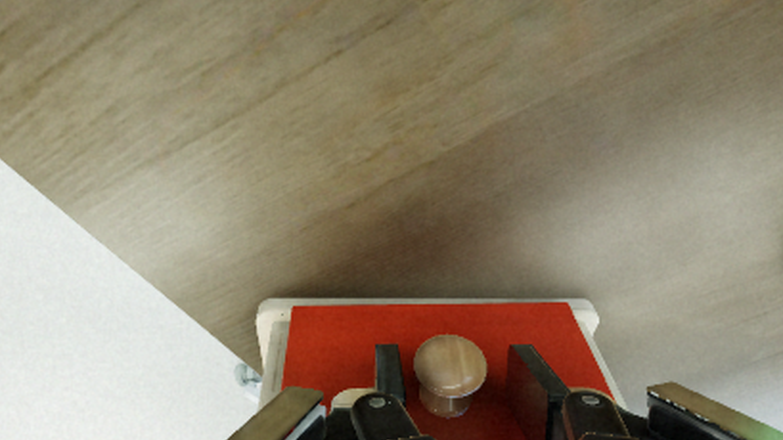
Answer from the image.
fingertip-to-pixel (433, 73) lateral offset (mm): left by 6
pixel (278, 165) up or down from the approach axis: up
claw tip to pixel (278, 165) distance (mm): 91
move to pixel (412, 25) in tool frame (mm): left by 14, up by 106 and forward by 7
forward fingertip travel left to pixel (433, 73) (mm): 13
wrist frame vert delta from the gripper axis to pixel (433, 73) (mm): up by 94
